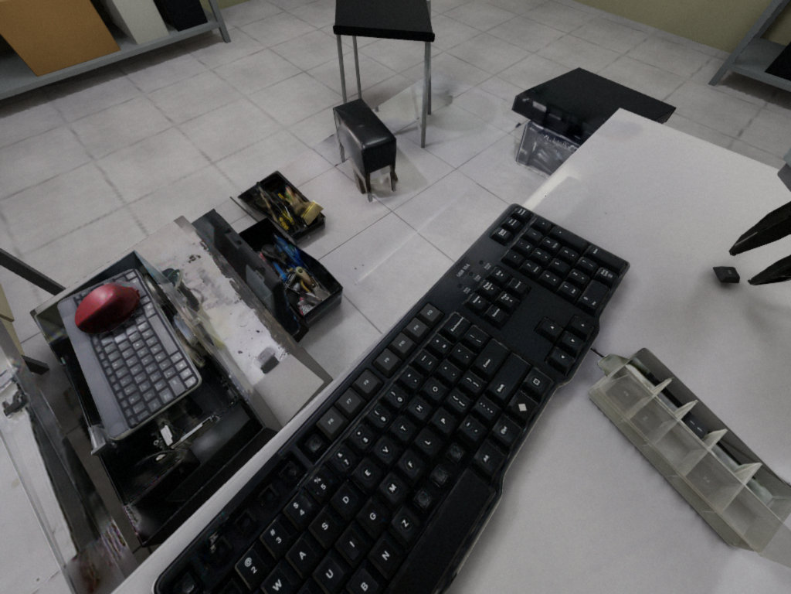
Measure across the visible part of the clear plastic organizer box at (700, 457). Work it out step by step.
Real size: about 6.1 cm
Edge pixels: (673, 485), (729, 428)
Apparent size = sqrt((729 - 673)^2 + (485 - 428)^2) = 80 px
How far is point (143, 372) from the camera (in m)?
0.50
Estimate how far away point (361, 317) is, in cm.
109.7
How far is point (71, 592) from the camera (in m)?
0.34
